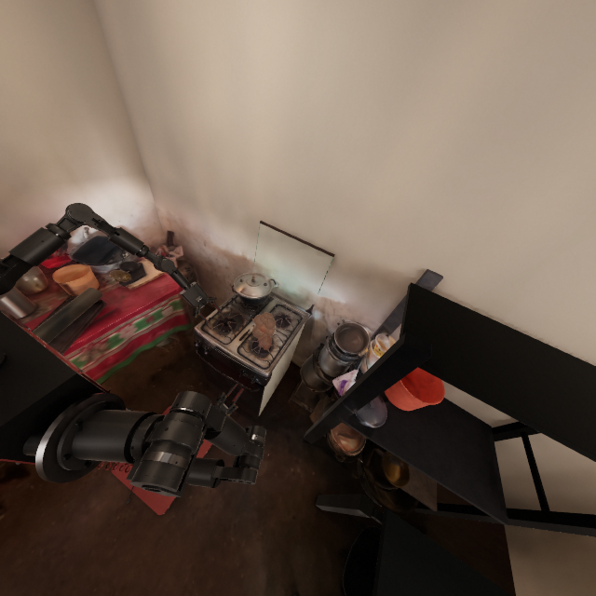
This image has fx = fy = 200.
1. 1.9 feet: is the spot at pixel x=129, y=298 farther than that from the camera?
yes
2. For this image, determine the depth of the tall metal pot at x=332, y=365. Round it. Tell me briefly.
Around 4 feet.
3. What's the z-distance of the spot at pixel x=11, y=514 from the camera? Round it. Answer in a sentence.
The camera is 4 feet from the spot at pixel x=11, y=514.
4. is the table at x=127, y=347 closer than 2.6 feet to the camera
no
